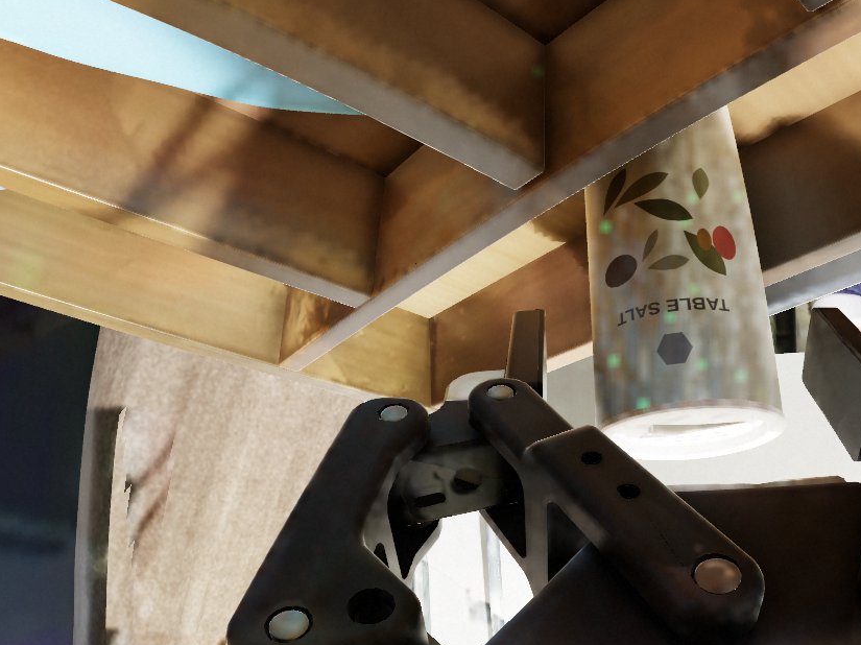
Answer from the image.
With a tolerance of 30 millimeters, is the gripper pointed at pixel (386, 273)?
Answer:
No.
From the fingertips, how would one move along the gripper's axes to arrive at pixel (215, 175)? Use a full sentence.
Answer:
From the current fingertip position, pixel (215, 175) is reached by moving 117 millimeters left, 41 millimeters up and 6 millimeters forward.
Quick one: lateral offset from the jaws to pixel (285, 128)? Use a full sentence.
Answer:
Relative to the jaws, the side-to-side position of pixel (285, 128) is 105 millimeters left.
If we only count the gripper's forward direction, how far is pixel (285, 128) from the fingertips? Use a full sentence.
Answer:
Pixel (285, 128) lies ahead of the gripper tips, along the gripper axis, by 30 millimeters.
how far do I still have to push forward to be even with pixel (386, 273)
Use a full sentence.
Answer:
Pixel (386, 273) lies ahead of the gripper tips, along the gripper axis, by 16 millimeters.
